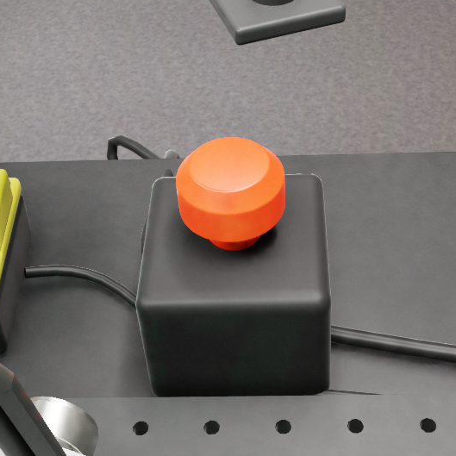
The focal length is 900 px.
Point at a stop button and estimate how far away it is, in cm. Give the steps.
Location: (234, 322)
Edges: (140, 267), (329, 265)
Size in the image = √((329 - 140)² + (267 - 265)²) = 189 px
True size ≈ 6.7 cm
Distance from the camera = focal length · true size / size in the image = 900 · 6.7 / 189 = 31.9 cm
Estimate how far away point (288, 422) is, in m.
0.32
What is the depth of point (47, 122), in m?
1.83
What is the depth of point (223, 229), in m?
0.30
